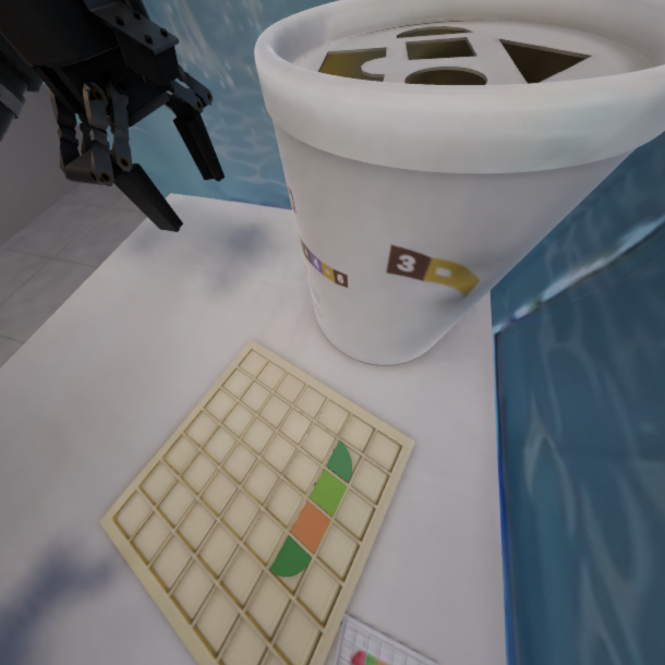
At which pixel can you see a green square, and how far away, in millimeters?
(327, 494), 191 millimeters

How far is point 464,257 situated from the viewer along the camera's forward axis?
9.6 centimetres

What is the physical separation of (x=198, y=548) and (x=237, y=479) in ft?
0.18

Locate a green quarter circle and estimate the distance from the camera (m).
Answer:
[343, 466], 0.200 m

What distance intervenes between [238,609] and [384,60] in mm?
379

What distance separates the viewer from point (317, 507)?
187 millimetres

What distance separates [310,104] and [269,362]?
9.00 inches

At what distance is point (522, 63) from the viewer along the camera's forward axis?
0.13 m

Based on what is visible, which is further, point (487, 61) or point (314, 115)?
point (487, 61)

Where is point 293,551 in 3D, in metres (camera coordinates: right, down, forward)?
(-0.034, 0.188, 0.174)

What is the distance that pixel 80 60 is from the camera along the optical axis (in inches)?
4.63

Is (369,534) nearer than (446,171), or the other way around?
(446,171)

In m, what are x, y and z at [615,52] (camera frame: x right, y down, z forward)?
(0.122, -0.121, 0.092)

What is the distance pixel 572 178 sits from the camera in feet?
0.23

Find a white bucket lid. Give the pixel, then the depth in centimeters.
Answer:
(394, 134), 6.1 centimeters

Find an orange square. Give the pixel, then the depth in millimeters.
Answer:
(316, 527), 181 millimeters

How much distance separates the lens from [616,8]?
0.320 feet

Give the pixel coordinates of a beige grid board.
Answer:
(237, 517)

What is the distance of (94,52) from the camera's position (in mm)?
122

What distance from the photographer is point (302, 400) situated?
0.23 meters

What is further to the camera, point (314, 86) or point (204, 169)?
point (204, 169)

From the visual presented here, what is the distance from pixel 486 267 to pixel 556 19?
0.465 ft

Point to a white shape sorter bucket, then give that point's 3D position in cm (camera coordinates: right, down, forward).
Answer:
[418,238], at (3.6, -4.0, 8.9)
